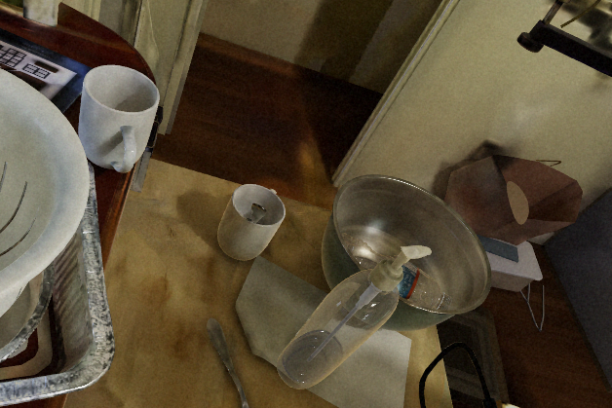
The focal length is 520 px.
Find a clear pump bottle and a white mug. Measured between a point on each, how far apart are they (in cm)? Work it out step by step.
Clear pump bottle: at (296, 365), depth: about 66.5 cm
White mug: at (109, 98), depth: about 62.8 cm
Gap in the image plane: about 40.0 cm
Depth gap = 66.5 - 62.8 = 3.7 cm
Distance = sqrt(gap in the image plane^2 + depth gap^2) = sqrt(40.0^2 + 3.7^2) = 40.2 cm
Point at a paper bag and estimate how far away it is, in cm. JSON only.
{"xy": [518, 210], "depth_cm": 194.3}
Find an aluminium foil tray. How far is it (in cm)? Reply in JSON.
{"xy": [72, 299], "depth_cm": 47.1}
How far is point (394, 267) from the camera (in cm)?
55.8
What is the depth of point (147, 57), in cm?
209.2
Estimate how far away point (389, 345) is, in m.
0.801
